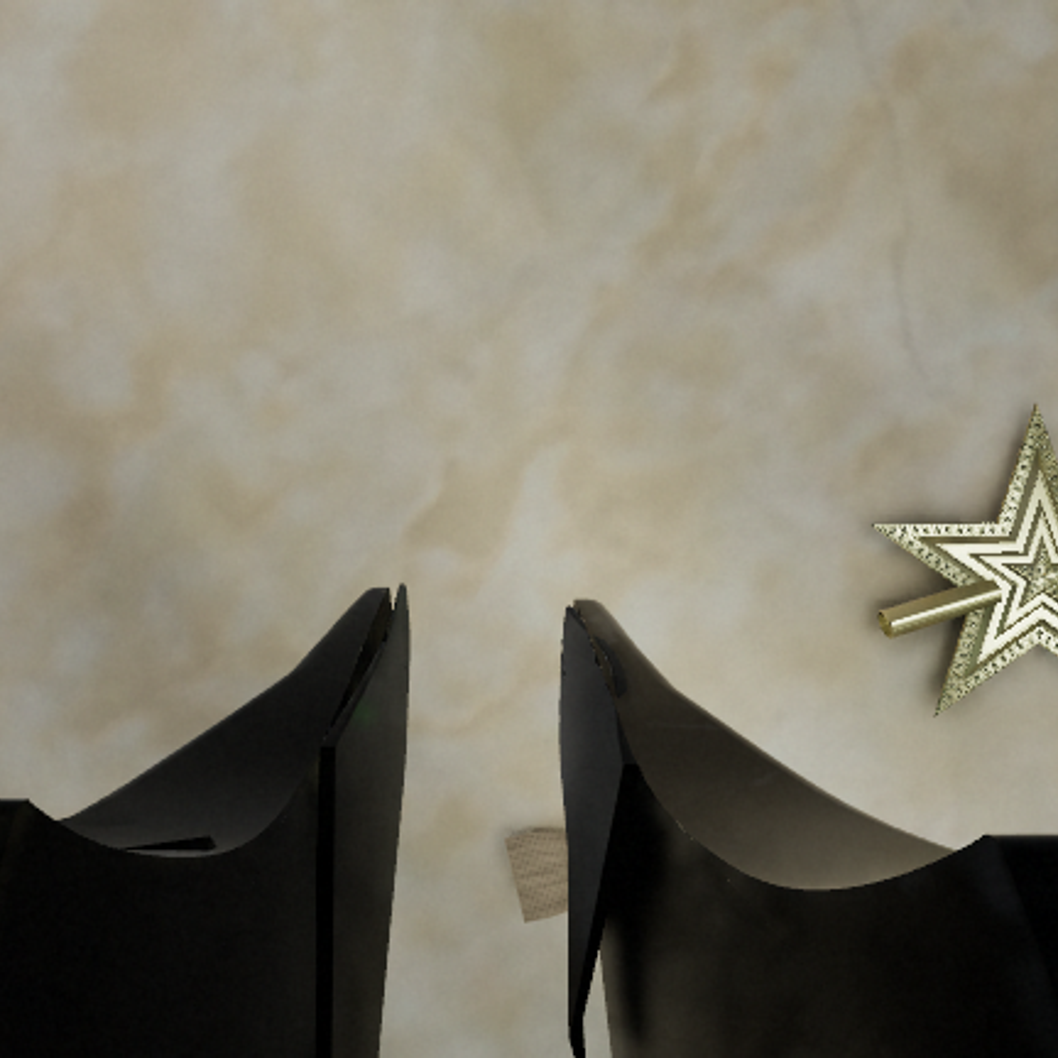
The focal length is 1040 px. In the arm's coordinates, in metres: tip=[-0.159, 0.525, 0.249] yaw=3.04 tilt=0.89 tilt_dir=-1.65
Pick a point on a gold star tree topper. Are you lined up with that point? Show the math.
Gold star tree topper: at (1005, 581)
Going straight down, the gripper lands at: (498, 544)
Error right in the image ~ 0.147 m
Error up in the image ~ -0.012 m
Image right, in the arm's axes = (cos(yaw), sin(yaw)) = (cos(3.04), sin(3.04)) = (-0.995, 0.101)
Image up, in the arm's axes = (-sin(yaw), cos(yaw)) = (-0.101, -0.995)
Move = error right * image right + error up * image up = 0.147 * (-0.995, 0.101) + (-0.012) * (-0.101, -0.995) = (-0.145, 0.027) m
Target = tip + move = (-0.159, 0.525) + (-0.145, 0.027) = (-0.304, 0.552) m
Length of the move = sqrt((-0.145)**2 + 0.027**2) = 0.147 m
Lined up (within 0.02 m)? 0.147 >= 0.02, so no
